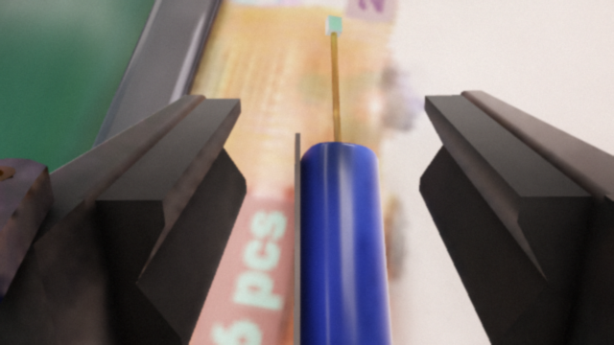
Q: If the end effector wanted to touch pixel x=53, y=38, how should it shift along each of its own axes, in centimeters?
A: 9.1 left, 1.7 up, 6.2 forward
Q: Distance from the end of the fingers to pixel x=19, y=57, please. Report lengths in centimeters. Leave out the unit.
A: 11.6
Q: How much do the fingers need to go left or right to get in line with pixel x=139, y=4, in centimeters?
A: 6.5 left
Q: How far does the TCP still need to travel forward to reach the level of pixel x=139, y=4, in centimeters? Leave out the unit.
A: 7.3
